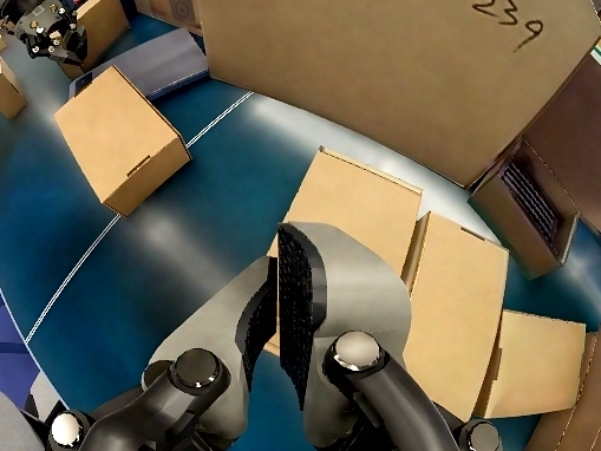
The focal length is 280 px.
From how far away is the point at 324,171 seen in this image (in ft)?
0.83

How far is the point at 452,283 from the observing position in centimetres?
22.6

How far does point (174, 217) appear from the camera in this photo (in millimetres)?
294

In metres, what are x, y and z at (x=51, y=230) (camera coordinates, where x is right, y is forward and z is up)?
(-0.341, 0.276, -0.006)

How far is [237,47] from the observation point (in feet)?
0.99

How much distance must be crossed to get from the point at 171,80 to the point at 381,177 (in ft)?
1.08

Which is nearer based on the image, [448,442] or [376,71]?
[448,442]

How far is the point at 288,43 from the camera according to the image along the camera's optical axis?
10.53 inches

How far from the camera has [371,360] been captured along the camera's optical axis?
0.04 metres

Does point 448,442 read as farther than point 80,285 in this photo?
No

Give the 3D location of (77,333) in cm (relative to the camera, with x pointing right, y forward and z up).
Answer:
(-25.9, 23.5, -12.7)

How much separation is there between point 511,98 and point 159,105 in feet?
1.46

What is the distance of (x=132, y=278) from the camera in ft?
0.87

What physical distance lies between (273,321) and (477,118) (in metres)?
0.29

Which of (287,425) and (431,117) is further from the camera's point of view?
(431,117)

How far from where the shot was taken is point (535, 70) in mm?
158

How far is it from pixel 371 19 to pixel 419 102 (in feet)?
0.33
